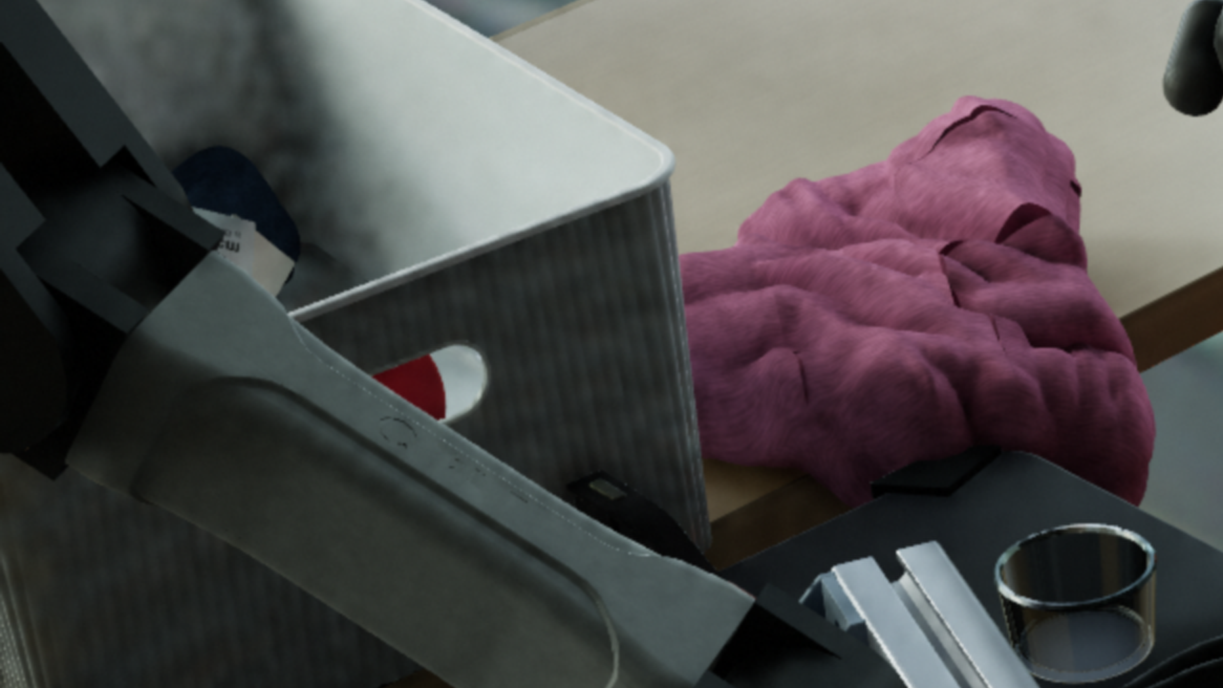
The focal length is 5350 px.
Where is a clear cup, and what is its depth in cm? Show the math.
Position in the image: (1071, 589)
Endpoints: (1001, 603), (1156, 603)
Span in pixels = 1156 − 1001 = 155 px
Real span ≈ 5.4 cm
Depth = focal length × real span ÷ span in pixels = 5350 × 5.4 ÷ 155 = 186.4 cm
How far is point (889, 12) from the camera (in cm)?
244.3
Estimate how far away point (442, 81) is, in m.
2.096
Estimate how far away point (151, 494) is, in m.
1.579
